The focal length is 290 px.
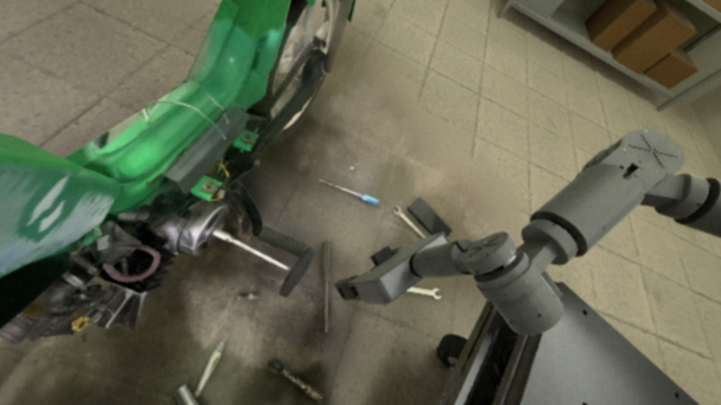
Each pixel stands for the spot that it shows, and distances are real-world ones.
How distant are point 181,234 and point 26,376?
0.445 m

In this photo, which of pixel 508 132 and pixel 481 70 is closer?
pixel 508 132

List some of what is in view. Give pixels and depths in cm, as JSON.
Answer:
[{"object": "silver ratchet handle", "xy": [277, 366], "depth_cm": 63.9}, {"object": "black phone", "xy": [423, 208], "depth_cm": 98.6}]

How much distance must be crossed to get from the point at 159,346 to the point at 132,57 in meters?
0.868

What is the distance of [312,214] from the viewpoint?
33.77 inches

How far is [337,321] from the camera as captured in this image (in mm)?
742

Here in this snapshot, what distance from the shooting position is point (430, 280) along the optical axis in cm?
88.2

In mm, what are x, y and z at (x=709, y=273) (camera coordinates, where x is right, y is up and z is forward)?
(1704, -351, 1368)

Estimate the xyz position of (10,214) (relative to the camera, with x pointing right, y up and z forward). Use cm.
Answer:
(-23.5, -0.9, 19.5)

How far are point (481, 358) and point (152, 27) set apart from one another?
1.367 m

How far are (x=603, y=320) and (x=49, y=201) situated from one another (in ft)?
2.444

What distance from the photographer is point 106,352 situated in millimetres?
580

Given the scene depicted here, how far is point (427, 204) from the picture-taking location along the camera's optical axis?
3.276ft

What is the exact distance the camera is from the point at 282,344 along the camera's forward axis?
0.682 m

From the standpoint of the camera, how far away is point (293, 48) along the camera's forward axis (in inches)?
29.29

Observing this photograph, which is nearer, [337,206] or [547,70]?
[337,206]

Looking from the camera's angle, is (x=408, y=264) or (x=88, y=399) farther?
(x=88, y=399)

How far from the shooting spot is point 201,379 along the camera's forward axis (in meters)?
0.597
